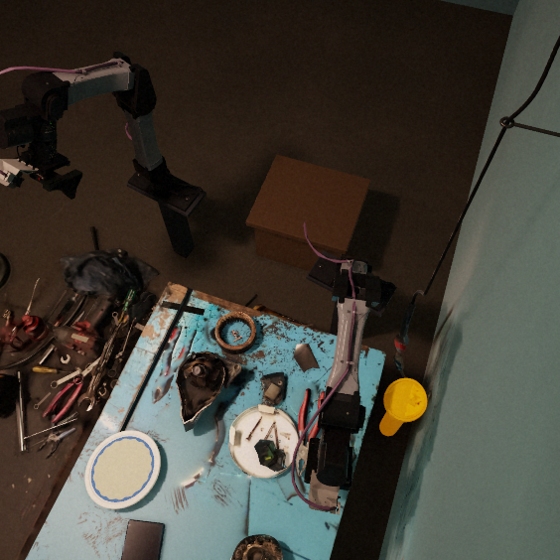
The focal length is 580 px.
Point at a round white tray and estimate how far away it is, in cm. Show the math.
Position in the image: (250, 462)
Edge pixels: (251, 476), (271, 407)
Span in pixels = sqrt((271 - 251)**2 + (476 - 407)**2) = 72 px
True span ~ 16.4 cm
Distance from the camera = focal length * true span / span in pixels = 580 * 16.4 / 72 = 132.1 cm
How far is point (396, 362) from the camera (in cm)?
149.0
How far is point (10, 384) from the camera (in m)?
1.756
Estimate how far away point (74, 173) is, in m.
1.306
